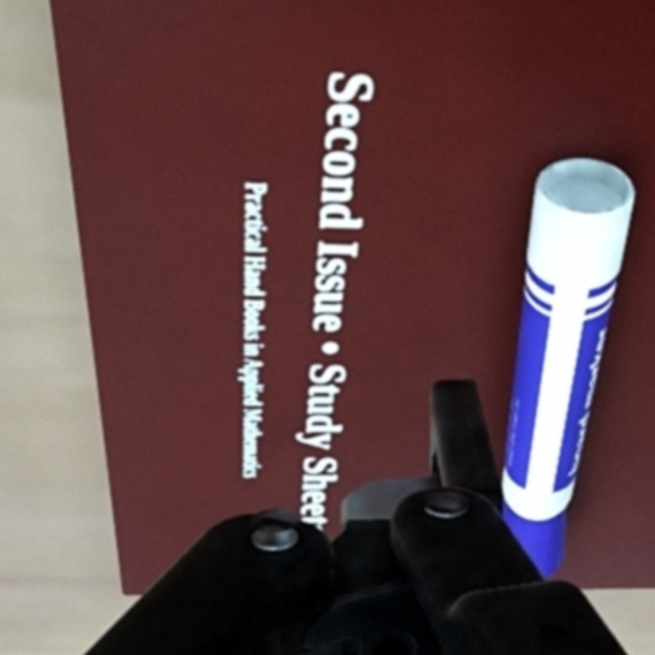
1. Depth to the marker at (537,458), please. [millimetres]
257 millimeters
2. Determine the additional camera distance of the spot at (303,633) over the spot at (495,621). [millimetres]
20 millimeters
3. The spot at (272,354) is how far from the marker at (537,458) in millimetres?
64 millimeters
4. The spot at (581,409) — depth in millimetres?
248 millimeters
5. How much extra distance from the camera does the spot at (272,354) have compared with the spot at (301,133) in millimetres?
37 millimeters
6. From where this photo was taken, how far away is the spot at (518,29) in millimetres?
206 millimeters
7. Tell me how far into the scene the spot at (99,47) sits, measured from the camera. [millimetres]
206 millimeters
